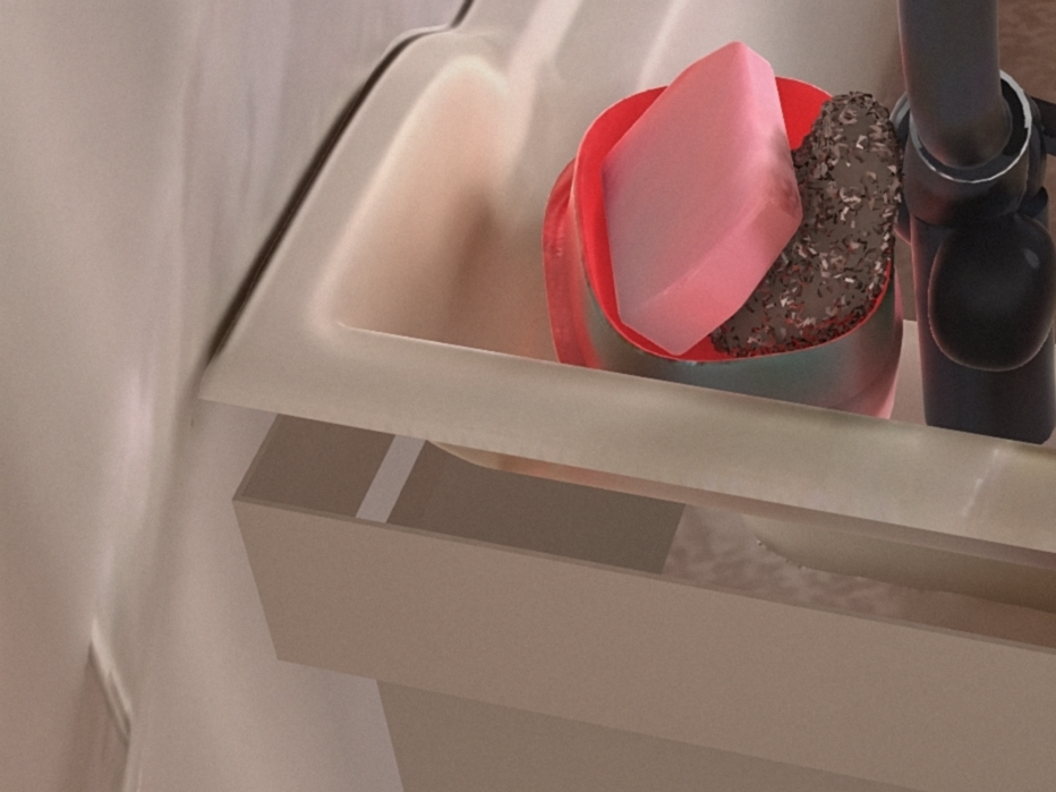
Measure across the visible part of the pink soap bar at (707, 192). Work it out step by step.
True span: about 6.8 cm
Opposite edges: (616, 294), (781, 111)
Span in pixels = sqrt((781 - 616)^2 + (294 - 111)^2) = 246 px
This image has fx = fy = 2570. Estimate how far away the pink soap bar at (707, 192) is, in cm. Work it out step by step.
Distance from the camera = focal length * true span / span in pixels = 2570 * 6.8 / 246 = 71.0 cm
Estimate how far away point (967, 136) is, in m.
0.622
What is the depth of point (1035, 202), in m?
0.695
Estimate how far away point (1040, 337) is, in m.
0.684
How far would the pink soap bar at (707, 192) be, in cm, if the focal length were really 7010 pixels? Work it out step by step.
Distance from the camera = focal length * true span / span in pixels = 7010 * 6.8 / 246 = 193.8 cm
